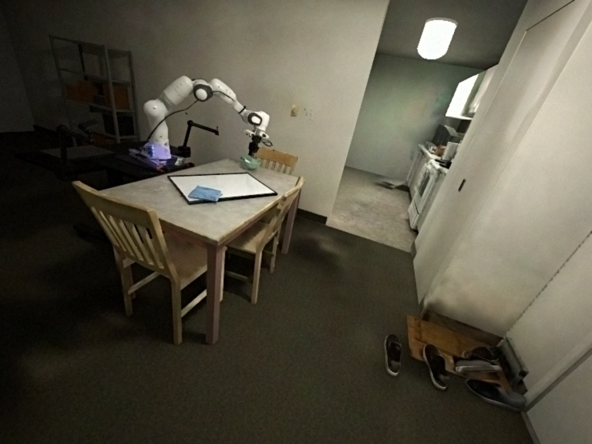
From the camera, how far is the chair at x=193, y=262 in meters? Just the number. 1.38
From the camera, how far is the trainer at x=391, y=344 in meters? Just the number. 1.57
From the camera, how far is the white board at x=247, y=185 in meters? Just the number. 1.69
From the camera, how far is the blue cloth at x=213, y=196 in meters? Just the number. 1.39
